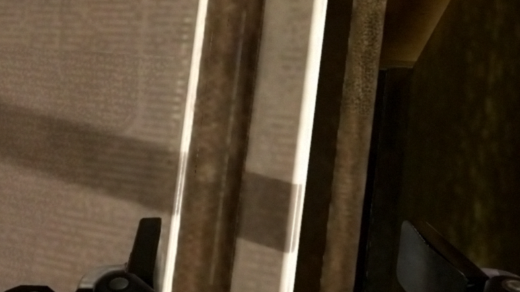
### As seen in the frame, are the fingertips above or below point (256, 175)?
below

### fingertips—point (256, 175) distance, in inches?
0.8 inches

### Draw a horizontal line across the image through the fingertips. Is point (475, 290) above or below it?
below

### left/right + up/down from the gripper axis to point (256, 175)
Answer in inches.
left by 0.2 inches, up by 0.7 inches

